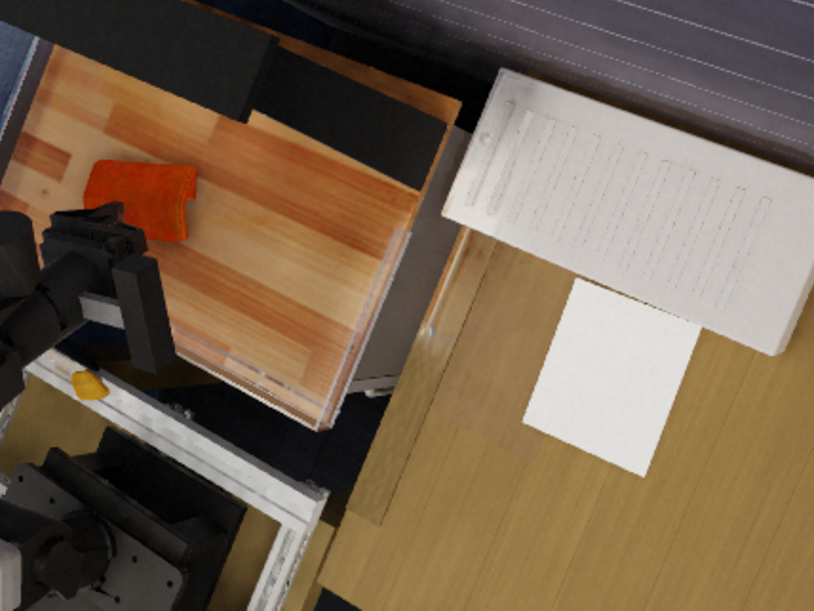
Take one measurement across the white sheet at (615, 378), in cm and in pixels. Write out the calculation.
True size ≈ 11.3 cm
Edge pixels: (548, 353), (673, 401)
Size in the image = √((673 − 548)² + (401 − 353)²) = 134 px
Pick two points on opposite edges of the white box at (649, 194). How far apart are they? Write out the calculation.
True size ≈ 13.5 cm
Edge pixels: (612, 287), (677, 128)
Size in the image = √((677 − 612)² + (287 − 128)²) = 172 px
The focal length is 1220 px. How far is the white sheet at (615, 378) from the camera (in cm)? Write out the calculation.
Depth = focal length × true size / size in the image = 1220 × 11.3 / 134 = 102.9 cm
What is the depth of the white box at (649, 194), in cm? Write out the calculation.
Depth = focal length × true size / size in the image = 1220 × 13.5 / 172 = 95.8 cm
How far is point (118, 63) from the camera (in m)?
0.76
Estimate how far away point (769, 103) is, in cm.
75.9
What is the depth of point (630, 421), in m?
1.07
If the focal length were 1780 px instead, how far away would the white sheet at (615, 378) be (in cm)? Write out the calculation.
Depth = focal length × true size / size in the image = 1780 × 11.3 / 134 = 150.1 cm
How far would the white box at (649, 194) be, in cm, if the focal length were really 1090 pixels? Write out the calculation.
Depth = focal length × true size / size in the image = 1090 × 13.5 / 172 = 85.6 cm
